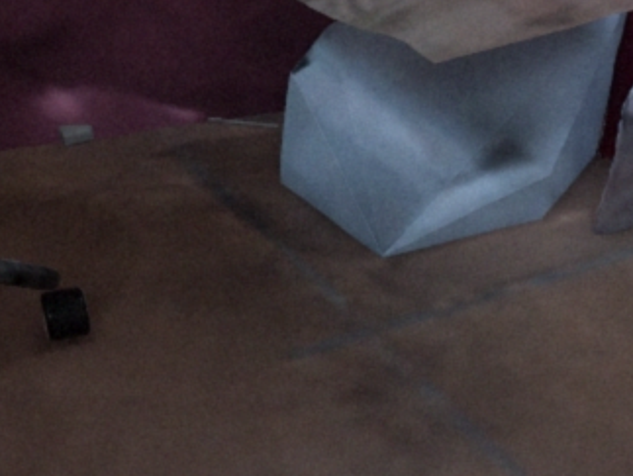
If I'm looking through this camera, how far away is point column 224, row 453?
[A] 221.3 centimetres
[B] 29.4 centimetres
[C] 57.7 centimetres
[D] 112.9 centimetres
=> [C]
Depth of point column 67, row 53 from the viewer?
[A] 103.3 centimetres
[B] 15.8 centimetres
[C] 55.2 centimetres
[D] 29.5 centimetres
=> [A]
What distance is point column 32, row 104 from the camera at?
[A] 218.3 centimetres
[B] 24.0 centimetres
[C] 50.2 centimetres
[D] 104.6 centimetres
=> [D]
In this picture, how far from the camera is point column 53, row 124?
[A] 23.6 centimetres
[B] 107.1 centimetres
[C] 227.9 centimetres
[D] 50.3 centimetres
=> [B]
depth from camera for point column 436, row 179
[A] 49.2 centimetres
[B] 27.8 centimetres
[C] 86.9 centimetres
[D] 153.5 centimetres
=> [C]
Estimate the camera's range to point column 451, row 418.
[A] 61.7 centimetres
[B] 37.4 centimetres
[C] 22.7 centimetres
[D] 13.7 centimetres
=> [A]
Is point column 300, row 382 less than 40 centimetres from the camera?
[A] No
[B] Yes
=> [A]
